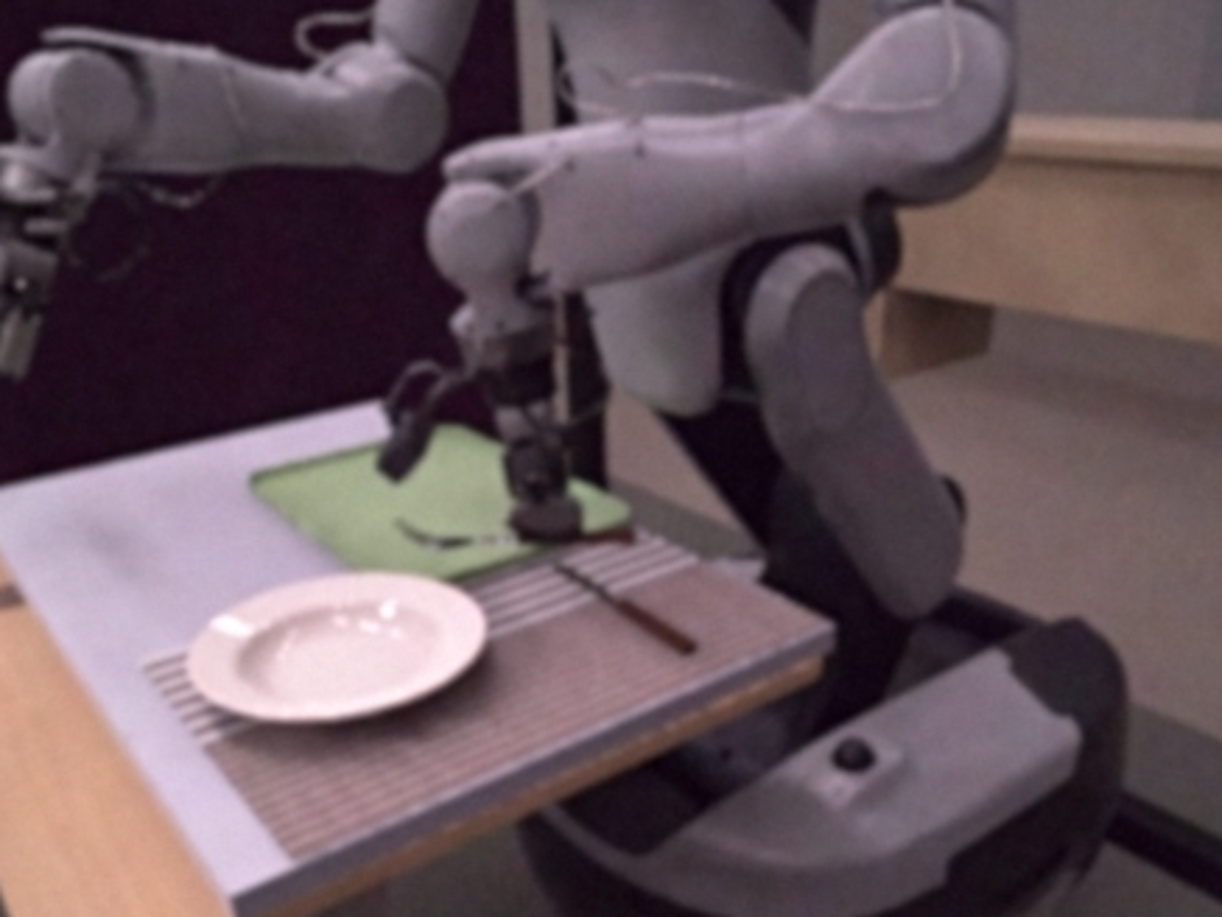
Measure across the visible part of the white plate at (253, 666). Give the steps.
True size ≈ 21.3 cm
Opposite edges: (188, 662), (486, 632)
Apparent size = √((486 − 188)² + (662 − 632)²) = 300 px
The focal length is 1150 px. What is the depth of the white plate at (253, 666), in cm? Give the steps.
Depth = focal length × true size / apparent size = 1150 × 21.3 / 300 = 81.7 cm
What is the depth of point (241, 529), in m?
1.139
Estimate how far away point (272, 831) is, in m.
0.699
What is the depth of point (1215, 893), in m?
1.490
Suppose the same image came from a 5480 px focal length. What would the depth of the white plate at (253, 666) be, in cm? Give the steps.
Depth = focal length × true size / apparent size = 5480 × 21.3 / 300 = 389.1 cm
